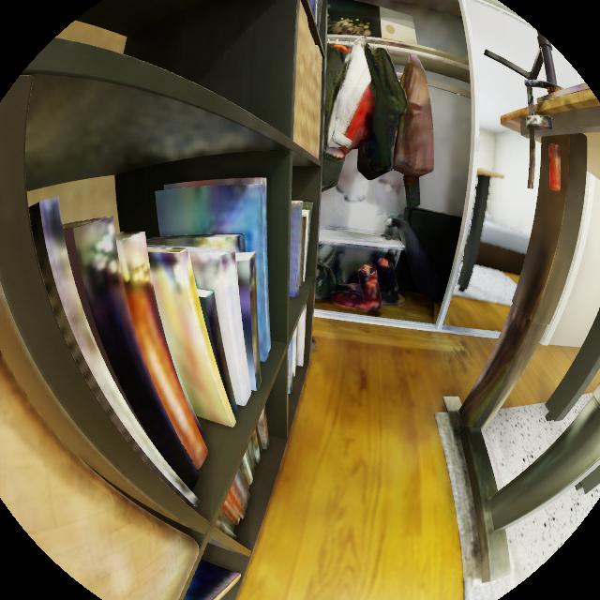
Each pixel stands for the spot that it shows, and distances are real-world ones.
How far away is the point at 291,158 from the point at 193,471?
42.0cm

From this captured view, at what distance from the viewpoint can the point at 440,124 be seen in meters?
1.239

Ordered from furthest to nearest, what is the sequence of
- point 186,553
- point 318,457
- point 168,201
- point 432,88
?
point 432,88
point 318,457
point 168,201
point 186,553

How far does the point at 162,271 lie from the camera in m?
0.168

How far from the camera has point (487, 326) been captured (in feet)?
3.719

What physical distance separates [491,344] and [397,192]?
1.175 m

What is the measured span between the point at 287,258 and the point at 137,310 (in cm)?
27.3

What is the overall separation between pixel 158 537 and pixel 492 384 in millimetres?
766

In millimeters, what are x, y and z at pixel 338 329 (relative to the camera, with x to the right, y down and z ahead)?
(193, 147, 1213)

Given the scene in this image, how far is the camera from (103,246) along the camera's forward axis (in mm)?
101

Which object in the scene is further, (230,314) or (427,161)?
(427,161)

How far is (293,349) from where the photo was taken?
0.789m

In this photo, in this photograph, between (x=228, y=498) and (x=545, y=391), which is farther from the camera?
(x=545, y=391)

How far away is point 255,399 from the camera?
0.336m

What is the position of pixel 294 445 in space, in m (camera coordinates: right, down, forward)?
(-0.015, 0.429, 0.643)

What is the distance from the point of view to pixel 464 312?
3.719 feet

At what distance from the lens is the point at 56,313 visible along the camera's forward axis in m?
0.077
